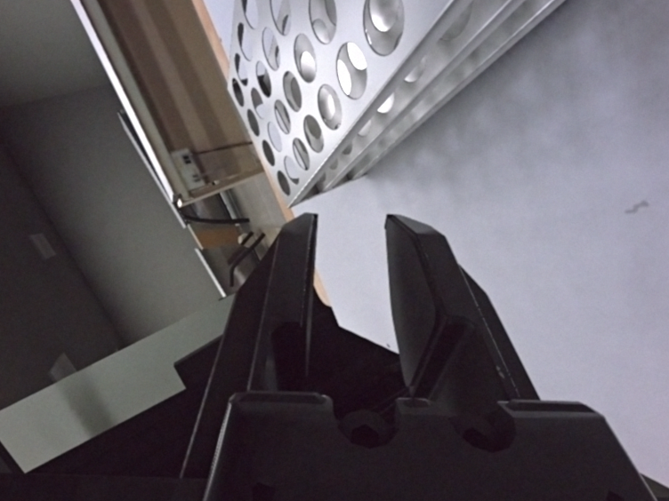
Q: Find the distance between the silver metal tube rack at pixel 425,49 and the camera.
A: approximately 9.5 centimetres
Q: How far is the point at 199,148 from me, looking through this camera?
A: approximately 142.3 centimetres
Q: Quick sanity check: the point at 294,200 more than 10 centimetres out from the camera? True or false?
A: true
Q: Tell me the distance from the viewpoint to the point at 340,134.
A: approximately 14.2 centimetres
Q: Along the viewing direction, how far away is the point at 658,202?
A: approximately 12.1 centimetres
